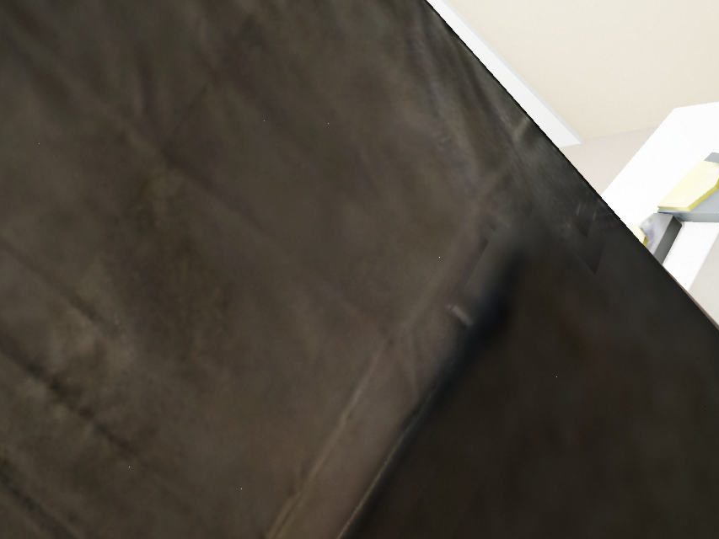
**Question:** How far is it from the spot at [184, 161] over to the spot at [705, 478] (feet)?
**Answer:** about 2.8 ft

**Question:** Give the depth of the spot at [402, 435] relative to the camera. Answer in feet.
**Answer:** about 9.1 ft

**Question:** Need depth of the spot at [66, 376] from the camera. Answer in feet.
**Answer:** about 8.3 ft

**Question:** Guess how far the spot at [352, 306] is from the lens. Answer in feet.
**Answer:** about 9.0 ft

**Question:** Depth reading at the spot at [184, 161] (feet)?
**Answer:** about 8.7 ft

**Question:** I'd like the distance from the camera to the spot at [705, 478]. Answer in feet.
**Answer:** about 10.1 ft

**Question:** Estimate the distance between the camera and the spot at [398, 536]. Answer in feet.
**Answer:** about 9.1 ft

